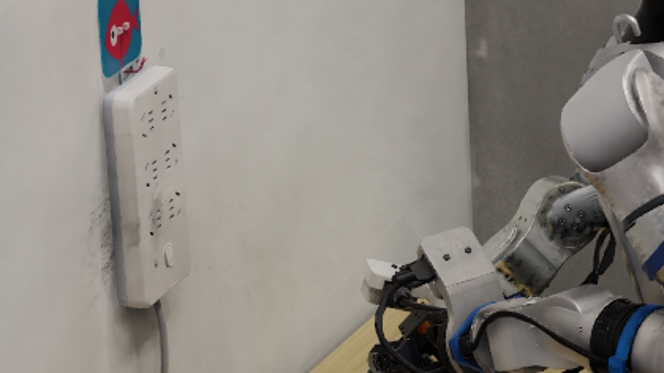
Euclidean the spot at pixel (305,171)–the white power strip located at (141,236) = 0.40 m.
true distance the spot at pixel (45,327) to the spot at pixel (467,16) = 0.91 m.
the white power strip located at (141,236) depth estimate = 3.72 m.
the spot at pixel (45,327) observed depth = 3.63 m.
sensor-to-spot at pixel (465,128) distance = 4.45 m.
